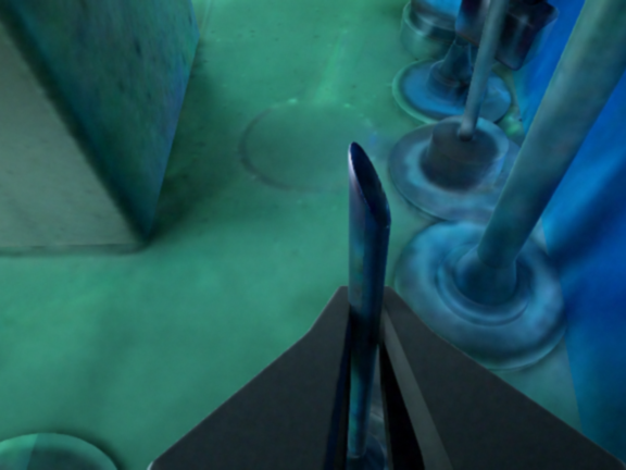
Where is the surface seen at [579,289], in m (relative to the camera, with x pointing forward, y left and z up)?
(0.248, -0.153, -0.031)

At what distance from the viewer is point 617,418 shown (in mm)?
199

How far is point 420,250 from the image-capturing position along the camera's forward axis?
0.295m

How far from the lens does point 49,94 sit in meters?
0.223

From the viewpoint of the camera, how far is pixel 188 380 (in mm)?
258

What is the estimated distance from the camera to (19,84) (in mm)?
218

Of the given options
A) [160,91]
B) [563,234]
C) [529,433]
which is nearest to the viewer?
[529,433]

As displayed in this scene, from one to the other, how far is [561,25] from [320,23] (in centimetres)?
26.3

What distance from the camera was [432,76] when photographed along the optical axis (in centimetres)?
39.1

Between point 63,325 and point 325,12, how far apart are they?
0.417m

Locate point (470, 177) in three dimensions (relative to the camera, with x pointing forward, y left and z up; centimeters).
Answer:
(31.3, -11.2, 4.0)

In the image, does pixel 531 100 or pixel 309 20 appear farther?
pixel 309 20

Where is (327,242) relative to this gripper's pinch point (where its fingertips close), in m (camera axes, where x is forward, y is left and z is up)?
(0.191, 0.004, 0.014)

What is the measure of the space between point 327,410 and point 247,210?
0.926 feet

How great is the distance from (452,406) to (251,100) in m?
0.392

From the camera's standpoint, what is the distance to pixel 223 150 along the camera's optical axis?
1.230 ft

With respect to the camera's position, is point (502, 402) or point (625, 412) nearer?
point (502, 402)

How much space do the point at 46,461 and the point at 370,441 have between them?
0.157m

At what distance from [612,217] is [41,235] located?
0.340 meters

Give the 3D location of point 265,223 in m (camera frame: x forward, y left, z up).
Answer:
(0.326, 0.033, 0.008)

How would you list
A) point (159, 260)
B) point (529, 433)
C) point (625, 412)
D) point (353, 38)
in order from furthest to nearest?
point (353, 38) > point (159, 260) > point (625, 412) > point (529, 433)

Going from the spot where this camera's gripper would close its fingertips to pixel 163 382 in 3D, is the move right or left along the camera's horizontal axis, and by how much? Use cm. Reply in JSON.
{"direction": "left", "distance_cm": 9.6}

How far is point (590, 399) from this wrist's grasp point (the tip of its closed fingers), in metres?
0.178

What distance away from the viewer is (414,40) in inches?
17.46

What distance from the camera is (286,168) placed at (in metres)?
0.360

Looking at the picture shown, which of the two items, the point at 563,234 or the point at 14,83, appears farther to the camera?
the point at 563,234

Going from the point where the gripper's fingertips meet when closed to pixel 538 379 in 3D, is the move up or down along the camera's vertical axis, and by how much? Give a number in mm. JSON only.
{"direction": "down", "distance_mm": 63}
